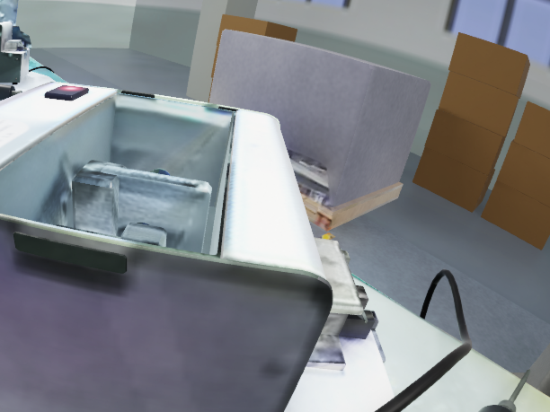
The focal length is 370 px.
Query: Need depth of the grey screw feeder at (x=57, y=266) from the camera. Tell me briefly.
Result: It's 64 mm away.
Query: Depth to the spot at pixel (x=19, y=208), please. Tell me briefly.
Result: About 89 mm from the camera.
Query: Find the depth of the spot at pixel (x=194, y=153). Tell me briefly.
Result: The depth is 178 mm.
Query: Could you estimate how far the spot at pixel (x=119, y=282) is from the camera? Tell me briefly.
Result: 66 mm, roughly.
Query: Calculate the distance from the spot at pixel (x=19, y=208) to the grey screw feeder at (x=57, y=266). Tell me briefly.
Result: About 40 mm, straight-line.
